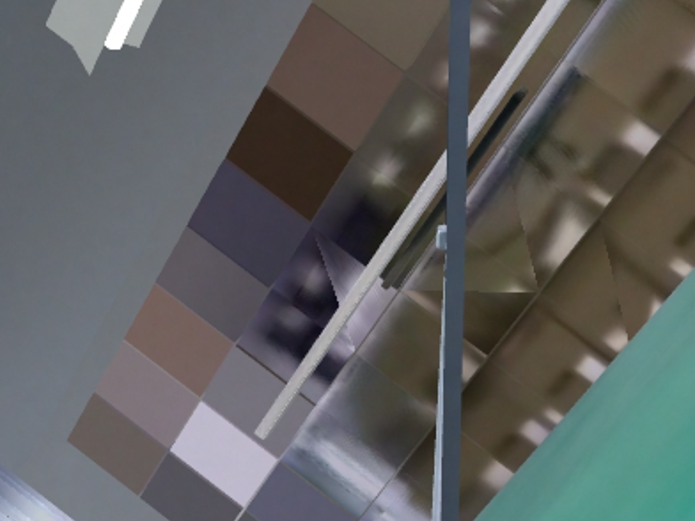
Query: What distance is there between pixel (454, 339) and pixel (447, 412)? Answer in metres.
Result: about 0.003 m
Query: What distance is there between pixel (456, 520) and pixel (449, 475)? Answer in metres.
Result: about 0.002 m
Query: What distance is there between pixel (463, 73) and pixel (449, 256)? Answer in metres.
Result: about 0.008 m
Query: Let me know the depth of pixel (456, 472). Answer in metres.
Result: about 0.062 m
Query: What's the range from the camera to pixel (449, 256)? Answer in metres.
Result: about 0.060 m
Query: what depth is pixel (456, 520) at
Answer in metres.
Result: about 0.063 m
